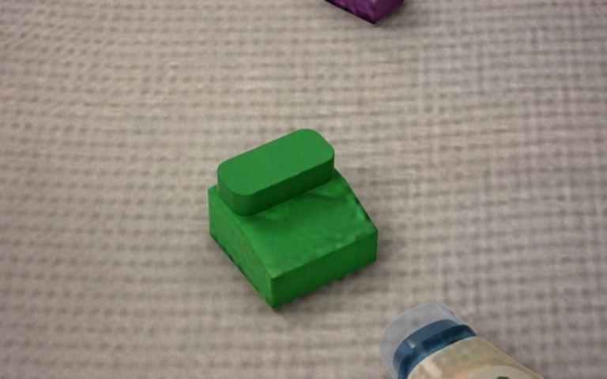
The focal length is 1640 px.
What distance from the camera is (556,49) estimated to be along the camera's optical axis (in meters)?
0.995

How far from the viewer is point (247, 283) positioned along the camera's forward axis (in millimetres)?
853

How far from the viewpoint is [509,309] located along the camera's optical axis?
841 millimetres

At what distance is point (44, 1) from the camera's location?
1025mm

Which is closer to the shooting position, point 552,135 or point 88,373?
point 88,373

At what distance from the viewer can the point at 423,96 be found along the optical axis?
962 mm

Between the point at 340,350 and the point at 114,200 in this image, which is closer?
the point at 340,350

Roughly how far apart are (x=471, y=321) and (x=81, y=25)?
328mm

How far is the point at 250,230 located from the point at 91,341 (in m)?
0.098

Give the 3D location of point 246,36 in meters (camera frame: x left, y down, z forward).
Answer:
(0.035, -0.094, 1.001)

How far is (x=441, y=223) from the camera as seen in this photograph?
886 mm

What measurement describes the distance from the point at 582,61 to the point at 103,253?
31.8cm

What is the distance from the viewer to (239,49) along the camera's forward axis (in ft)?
3.256

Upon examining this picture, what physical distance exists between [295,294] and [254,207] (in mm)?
50

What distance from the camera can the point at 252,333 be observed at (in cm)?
82.8

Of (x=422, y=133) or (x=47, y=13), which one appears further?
(x=47, y=13)

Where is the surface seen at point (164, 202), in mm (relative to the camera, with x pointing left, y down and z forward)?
(76, 7, 896)

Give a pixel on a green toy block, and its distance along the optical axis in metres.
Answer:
(294, 212), 0.844 metres
